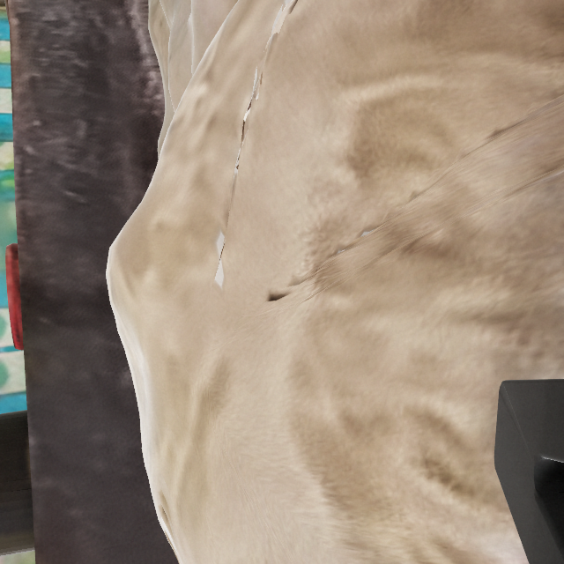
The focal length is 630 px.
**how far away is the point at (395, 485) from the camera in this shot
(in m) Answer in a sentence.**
I'd estimate 0.120 m.

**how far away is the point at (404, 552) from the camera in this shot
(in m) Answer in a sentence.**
I'd estimate 0.125 m.

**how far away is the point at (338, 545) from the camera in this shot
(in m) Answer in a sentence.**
I'd estimate 0.131 m.

